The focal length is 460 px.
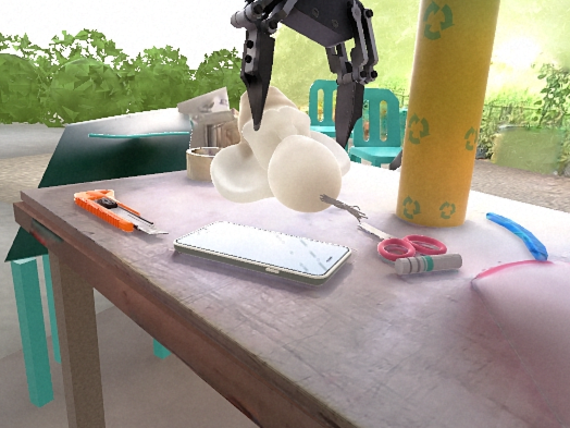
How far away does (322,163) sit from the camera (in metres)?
0.279

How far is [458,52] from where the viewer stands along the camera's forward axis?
1.619 ft

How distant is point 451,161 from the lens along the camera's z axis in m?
0.530

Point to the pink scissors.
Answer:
(387,241)

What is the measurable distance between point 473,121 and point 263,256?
30.2 cm

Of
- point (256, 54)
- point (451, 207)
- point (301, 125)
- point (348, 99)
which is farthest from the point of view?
point (451, 207)

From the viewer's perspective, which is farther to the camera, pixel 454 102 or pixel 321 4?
pixel 454 102

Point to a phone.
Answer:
(255, 242)

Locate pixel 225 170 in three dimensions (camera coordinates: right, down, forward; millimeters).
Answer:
(-42, -31, 333)

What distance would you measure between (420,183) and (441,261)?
154 millimetres

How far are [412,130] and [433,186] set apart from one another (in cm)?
7.4

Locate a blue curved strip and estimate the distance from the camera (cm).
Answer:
(520, 231), 52.6 cm

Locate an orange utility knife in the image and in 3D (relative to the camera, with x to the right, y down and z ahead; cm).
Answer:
(128,216), at (-17.3, 0.2, 52.9)

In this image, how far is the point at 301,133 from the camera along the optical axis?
318 millimetres

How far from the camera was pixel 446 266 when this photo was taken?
1.386 feet

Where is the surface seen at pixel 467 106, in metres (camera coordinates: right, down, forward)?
(0.210, -0.124, 0.511)

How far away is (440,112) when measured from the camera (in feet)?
1.695

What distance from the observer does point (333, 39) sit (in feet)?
1.141

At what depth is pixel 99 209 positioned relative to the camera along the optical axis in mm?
535

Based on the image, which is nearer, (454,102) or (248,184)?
(248,184)

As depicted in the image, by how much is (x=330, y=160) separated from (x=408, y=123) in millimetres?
311

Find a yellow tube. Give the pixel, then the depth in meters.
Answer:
(428,171), 0.540 meters
